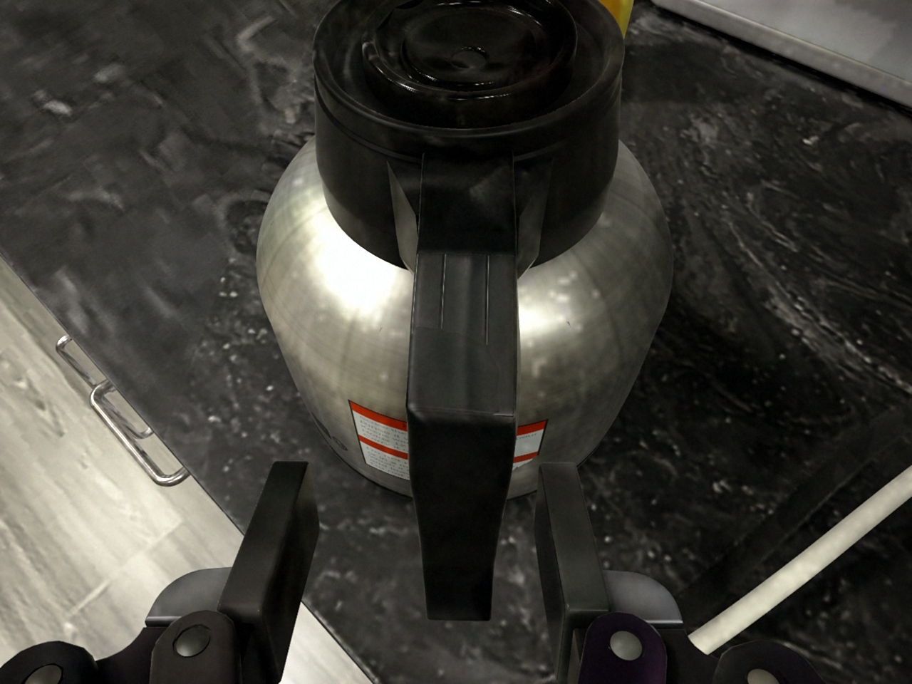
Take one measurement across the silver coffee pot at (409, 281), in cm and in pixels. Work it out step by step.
Actual size ≈ 13.9 cm
Edge pixels: (265, 311), (664, 311)
Apparent size = 664 - 265 = 399 px
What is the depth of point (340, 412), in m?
0.224
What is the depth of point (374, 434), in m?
0.222
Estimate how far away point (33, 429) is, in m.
1.205
